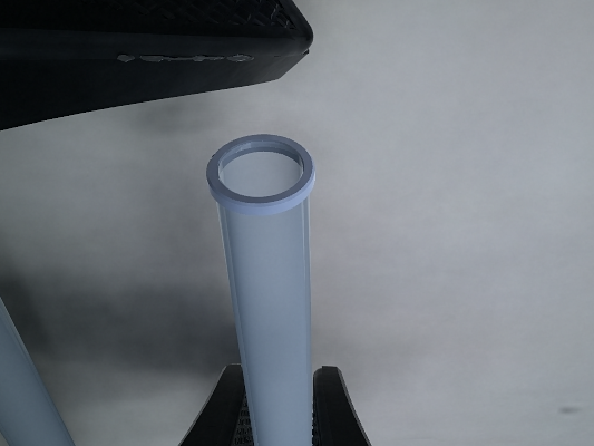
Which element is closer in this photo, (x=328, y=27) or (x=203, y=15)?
(x=203, y=15)

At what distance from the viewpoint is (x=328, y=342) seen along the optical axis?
0.145 m

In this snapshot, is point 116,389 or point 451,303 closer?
point 451,303

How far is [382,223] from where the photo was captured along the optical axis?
121 millimetres

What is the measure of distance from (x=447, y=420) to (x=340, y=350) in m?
0.041

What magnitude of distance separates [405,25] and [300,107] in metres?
0.021

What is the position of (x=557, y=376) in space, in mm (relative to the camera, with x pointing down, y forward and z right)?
(36, 152, 62)

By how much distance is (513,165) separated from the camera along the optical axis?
11.1 centimetres

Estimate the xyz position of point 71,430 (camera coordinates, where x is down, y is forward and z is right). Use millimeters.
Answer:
(54, 172, -59)

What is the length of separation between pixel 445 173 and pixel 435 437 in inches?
3.50

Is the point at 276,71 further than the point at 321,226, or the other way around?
the point at 321,226

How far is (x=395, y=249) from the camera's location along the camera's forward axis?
0.411 ft

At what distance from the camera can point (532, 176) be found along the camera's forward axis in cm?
11.3

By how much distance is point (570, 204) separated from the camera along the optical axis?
0.117 metres

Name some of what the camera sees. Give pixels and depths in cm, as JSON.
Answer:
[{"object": "tube", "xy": [279, 346], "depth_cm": 10.3}]

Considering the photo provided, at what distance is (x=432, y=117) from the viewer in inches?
4.14

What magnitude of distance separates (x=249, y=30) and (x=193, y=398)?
0.391 feet

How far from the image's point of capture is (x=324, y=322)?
14.0 cm
